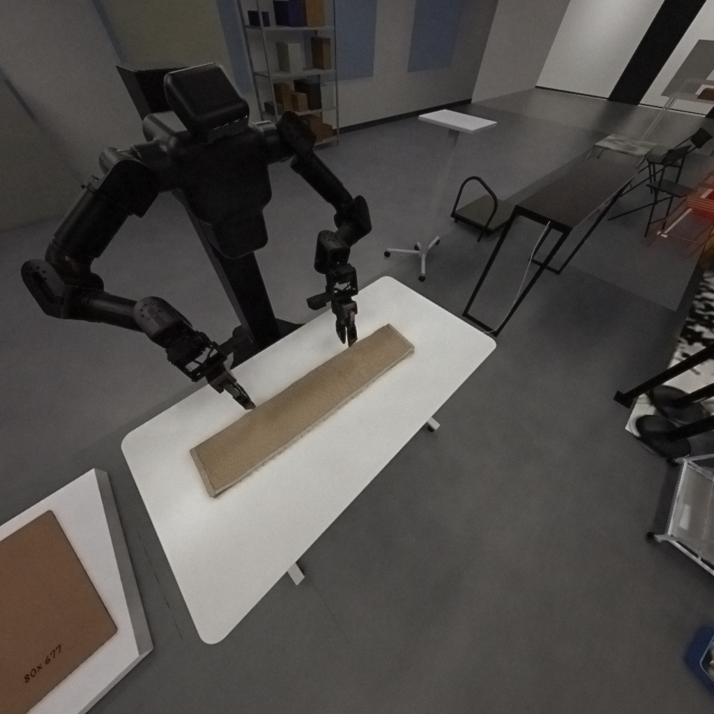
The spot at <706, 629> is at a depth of 1122 mm.
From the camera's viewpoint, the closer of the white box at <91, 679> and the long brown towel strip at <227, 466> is the long brown towel strip.
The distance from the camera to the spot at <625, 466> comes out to 1546 mm.
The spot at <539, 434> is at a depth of 1648 mm.
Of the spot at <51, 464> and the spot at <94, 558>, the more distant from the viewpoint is the spot at <51, 464>.
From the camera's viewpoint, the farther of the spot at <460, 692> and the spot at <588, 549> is the spot at <588, 549>.
